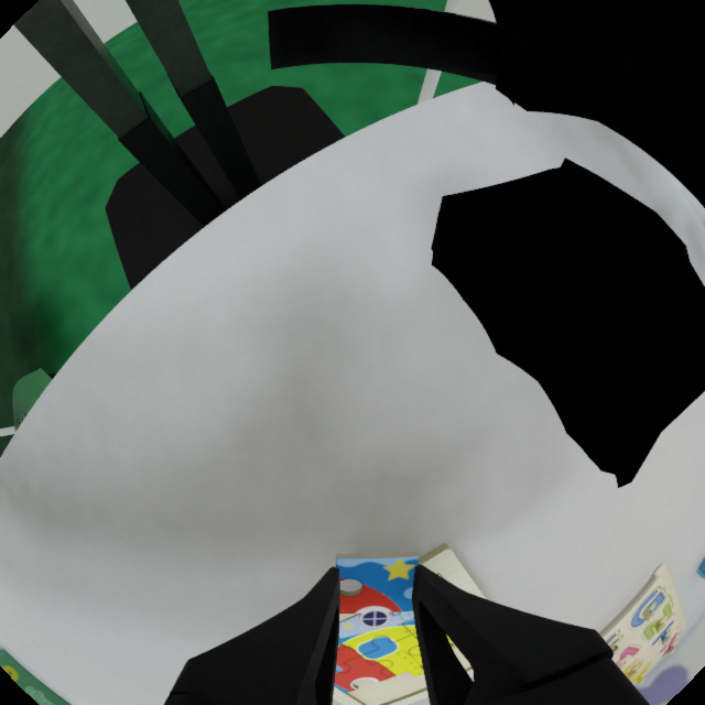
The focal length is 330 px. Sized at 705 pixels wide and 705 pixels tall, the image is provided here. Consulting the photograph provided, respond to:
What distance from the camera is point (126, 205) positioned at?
619mm

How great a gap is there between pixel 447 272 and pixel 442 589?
88mm

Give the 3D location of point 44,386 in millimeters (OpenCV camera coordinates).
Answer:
(-598, 65, 427)

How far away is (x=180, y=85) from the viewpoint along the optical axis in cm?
25.9

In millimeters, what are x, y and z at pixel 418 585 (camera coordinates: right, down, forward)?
(22, 77, 87)

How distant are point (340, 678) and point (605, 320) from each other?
0.200m

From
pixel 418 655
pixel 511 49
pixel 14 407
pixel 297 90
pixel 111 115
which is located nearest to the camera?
pixel 511 49

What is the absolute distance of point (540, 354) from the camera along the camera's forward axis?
0.016 m

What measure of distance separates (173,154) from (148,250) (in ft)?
1.095

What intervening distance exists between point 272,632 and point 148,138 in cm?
49.5

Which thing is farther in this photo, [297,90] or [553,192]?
[297,90]

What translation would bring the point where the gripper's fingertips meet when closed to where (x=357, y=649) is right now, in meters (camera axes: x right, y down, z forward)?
(-0.006, 0.062, 0.014)

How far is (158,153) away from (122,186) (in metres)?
0.455

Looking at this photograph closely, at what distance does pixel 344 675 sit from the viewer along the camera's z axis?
0.110 metres

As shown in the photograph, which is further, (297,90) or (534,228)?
(297,90)

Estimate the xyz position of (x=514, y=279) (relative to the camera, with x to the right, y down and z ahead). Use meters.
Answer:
(0.009, -0.004, 0.017)

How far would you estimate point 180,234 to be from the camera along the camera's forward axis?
0.621 m

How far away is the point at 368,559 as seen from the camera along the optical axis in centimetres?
9.4

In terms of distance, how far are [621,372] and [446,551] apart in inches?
5.20

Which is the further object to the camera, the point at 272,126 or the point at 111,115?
the point at 272,126

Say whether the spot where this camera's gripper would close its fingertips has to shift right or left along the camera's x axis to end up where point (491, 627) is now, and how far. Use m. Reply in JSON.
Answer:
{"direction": "right", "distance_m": 0.019}

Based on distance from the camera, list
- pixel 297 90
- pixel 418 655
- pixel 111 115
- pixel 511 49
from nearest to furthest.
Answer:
pixel 511 49, pixel 418 655, pixel 111 115, pixel 297 90

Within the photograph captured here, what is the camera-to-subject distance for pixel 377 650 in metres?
0.112

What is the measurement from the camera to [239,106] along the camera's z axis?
2.088 ft

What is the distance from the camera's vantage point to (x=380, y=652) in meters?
0.112

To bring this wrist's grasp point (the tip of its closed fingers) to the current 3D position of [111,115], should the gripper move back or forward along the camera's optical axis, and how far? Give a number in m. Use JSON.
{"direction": "forward", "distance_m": 0.136}

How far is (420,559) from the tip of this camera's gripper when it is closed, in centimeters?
3.0
